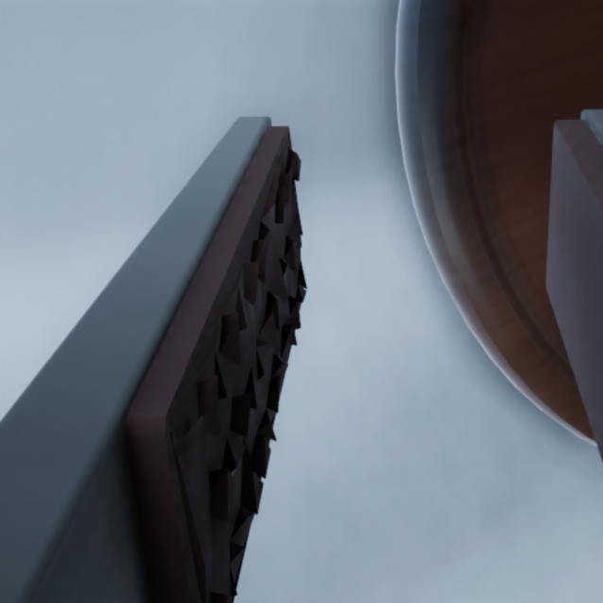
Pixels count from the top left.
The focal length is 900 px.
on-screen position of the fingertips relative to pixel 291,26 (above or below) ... Below.
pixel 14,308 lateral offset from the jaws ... Left 6.2 centimetres.
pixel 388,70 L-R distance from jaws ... Left 0.5 centimetres.
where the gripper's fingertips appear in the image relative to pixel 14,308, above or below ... Above.
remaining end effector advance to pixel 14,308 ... 3.3 centimetres.
